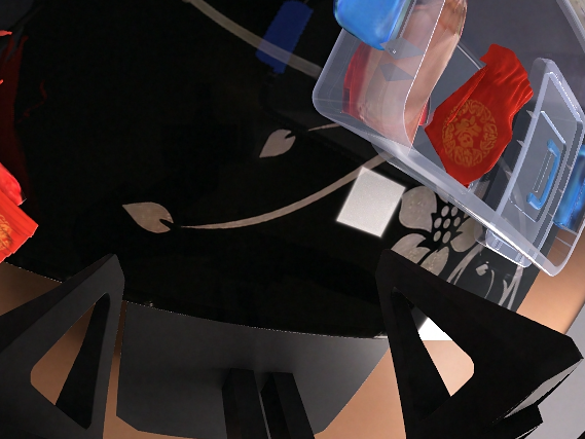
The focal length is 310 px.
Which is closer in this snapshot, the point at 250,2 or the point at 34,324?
the point at 34,324

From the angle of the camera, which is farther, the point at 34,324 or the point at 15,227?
the point at 15,227

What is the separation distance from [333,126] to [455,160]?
0.450 ft

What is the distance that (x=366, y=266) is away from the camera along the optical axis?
1.102 feet

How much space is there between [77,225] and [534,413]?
31.7cm

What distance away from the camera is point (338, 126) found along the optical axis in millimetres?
267

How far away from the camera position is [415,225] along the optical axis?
0.334m

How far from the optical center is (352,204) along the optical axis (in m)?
0.300

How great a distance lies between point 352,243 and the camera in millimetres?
318

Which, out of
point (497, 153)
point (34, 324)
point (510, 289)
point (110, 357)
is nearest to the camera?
point (34, 324)

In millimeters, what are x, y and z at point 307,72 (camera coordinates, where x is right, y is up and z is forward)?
(15, 122, 241)

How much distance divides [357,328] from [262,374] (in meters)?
0.365

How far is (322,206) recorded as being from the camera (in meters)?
0.292

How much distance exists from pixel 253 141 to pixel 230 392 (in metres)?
0.530

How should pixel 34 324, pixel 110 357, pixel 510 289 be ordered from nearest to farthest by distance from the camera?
pixel 34 324, pixel 110 357, pixel 510 289

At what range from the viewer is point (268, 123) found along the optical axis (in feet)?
0.819

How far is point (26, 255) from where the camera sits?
229 millimetres

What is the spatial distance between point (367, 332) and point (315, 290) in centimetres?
11.5

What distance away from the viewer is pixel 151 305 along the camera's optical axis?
0.286 m

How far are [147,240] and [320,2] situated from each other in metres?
0.258

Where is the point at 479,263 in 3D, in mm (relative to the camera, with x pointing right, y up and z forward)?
(273, -66, 399)

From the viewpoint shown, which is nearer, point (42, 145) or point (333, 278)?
point (42, 145)

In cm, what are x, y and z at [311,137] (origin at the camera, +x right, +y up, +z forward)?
(1.7, 7.1, 26.4)
